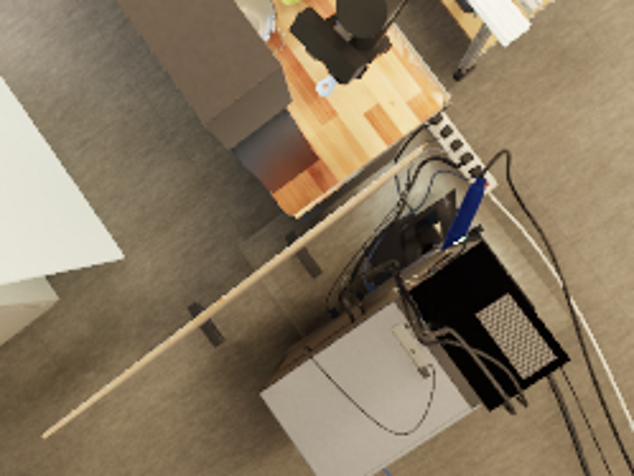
* **sensor-to-surface at (82, 133) distance:** 1.48 m.
* **less depth (the surface at (11, 439) vs the surface at (413, 95)):** The surface at (413, 95).
* **the surface at (263, 372) observed depth:** 1.43 m.
* **the surface at (26, 332) range from camera:** 1.45 m.
* **the surface at (52, 418) camera depth:** 1.44 m.
* **straight-line distance the surface at (11, 439) to the surface at (413, 95):** 1.32 m.
* **the surface at (217, 421) distance from lens:** 1.42 m.
